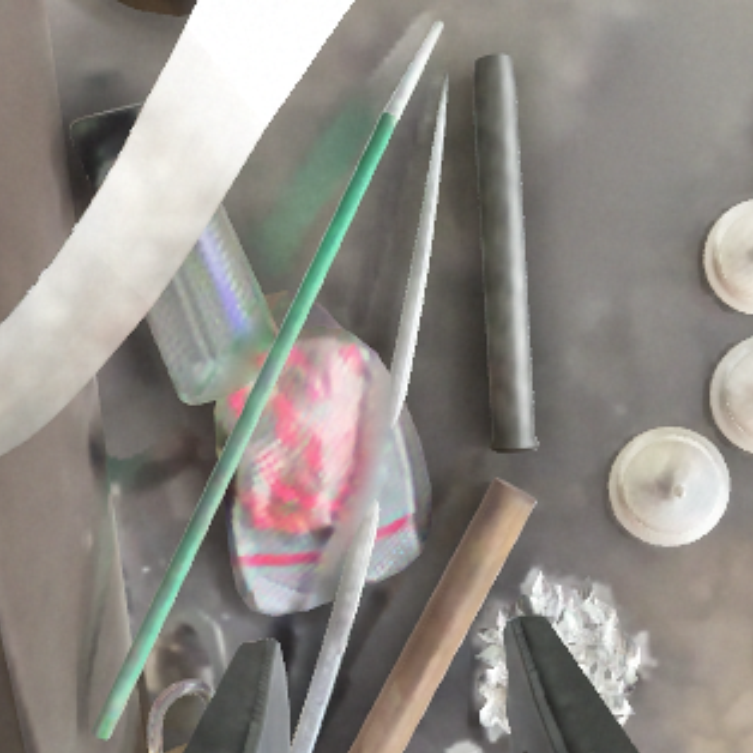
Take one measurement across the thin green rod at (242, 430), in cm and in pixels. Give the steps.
Real size ≈ 16.5 cm
Edge pixels: (98, 738), (432, 26)
Apparent size = √((432 − 98)² + (738 − 26)²) = 786 px
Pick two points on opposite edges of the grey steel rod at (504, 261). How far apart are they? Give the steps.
Real size ≈ 8.8 cm
Edge pixels: (495, 55), (514, 452)
Apparent size = √((514 − 495)² + (452 − 55)²) = 397 px
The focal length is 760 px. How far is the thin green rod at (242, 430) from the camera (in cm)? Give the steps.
Distance from the camera = focal length × real size ÷ apparent size = 760 × 16.5 ÷ 786 = 16.0 cm
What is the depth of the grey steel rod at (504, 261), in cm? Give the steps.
Distance from the camera = focal length × real size ÷ apparent size = 760 × 8.8 ÷ 397 = 16.8 cm
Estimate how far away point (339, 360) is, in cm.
17.0
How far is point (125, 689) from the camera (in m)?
0.150
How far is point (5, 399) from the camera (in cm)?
11.6
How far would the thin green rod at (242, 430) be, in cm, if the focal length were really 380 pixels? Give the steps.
Distance from the camera = focal length × real size ÷ apparent size = 380 × 16.5 ÷ 786 = 8.0 cm
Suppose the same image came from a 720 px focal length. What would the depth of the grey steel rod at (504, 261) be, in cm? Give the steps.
Distance from the camera = focal length × real size ÷ apparent size = 720 × 8.8 ÷ 397 = 16.0 cm
